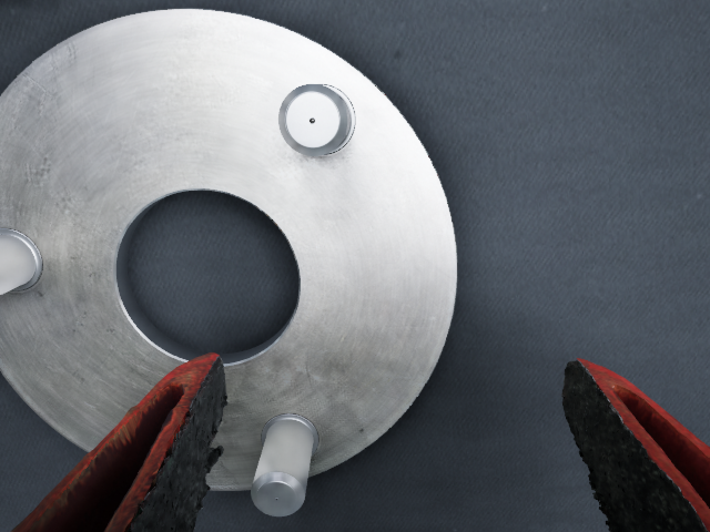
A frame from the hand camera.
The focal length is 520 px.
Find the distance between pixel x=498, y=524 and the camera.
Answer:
Pixel x=498, y=524 sits about 173 millimetres away.
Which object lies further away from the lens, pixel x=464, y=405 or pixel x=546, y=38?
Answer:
Pixel x=464, y=405 is further away.
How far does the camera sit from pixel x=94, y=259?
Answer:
Estimated at 141 millimetres.
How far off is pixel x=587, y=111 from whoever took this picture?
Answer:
136 millimetres.
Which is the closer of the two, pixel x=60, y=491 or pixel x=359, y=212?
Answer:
Going with pixel x=60, y=491.
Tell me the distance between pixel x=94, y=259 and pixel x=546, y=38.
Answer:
approx 132 millimetres
